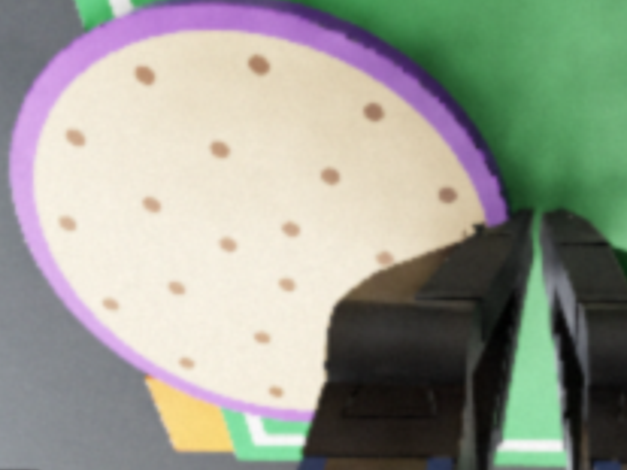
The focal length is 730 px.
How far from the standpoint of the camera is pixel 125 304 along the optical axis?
0.19 metres

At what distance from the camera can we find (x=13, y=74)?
0.29 meters

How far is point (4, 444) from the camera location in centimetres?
40.9

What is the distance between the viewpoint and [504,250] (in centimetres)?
12.6

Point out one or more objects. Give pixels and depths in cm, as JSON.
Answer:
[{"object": "crispbread", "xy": [271, 162], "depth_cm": 16.0}]

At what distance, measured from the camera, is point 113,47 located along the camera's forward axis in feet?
0.51

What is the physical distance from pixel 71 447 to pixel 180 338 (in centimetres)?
23.1

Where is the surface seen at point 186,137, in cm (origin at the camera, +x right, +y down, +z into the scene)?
(-2.2, -1.9, 16.3)

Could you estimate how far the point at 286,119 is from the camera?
15.4 cm

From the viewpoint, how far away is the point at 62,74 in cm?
16.2

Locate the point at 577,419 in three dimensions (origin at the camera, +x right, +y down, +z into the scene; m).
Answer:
(0.047, 0.033, 0.122)

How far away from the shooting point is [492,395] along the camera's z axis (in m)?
0.13
